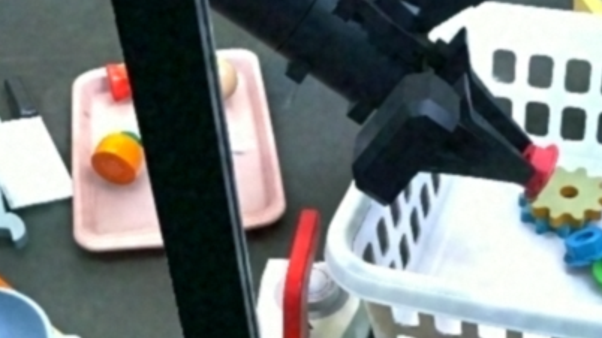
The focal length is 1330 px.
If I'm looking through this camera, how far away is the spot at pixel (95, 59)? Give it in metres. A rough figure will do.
~1.10 m
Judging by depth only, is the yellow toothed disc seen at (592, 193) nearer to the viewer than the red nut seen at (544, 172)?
no
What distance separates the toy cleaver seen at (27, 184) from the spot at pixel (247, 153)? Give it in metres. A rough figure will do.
~0.16 m
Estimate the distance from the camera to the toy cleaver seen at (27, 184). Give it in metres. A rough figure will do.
~0.97 m
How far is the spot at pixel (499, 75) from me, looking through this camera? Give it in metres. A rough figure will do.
~1.03 m
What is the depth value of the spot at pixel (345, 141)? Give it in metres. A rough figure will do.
~0.99 m
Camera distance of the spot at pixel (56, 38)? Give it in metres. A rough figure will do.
~1.13 m
